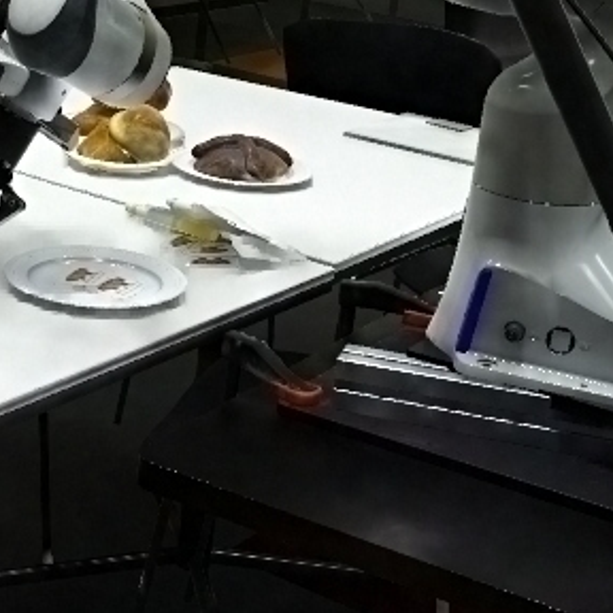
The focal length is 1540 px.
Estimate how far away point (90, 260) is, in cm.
165.4
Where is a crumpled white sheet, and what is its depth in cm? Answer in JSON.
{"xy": [245, 241], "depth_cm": 170.1}
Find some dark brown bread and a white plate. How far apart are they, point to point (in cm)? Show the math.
Dark brown bread: pixel (247, 154), depth ≈ 199.6 cm
White plate: pixel (35, 275), depth ≈ 160.1 cm
Gap in the image plane ≈ 31.9 cm
Depth gap = 199.6 − 160.1 = 39.5 cm
Distance = √(gap in the image plane² + depth gap²) = √(31.9² + 39.5²) = 50.8 cm
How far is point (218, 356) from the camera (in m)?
2.308
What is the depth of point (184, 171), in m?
1.993
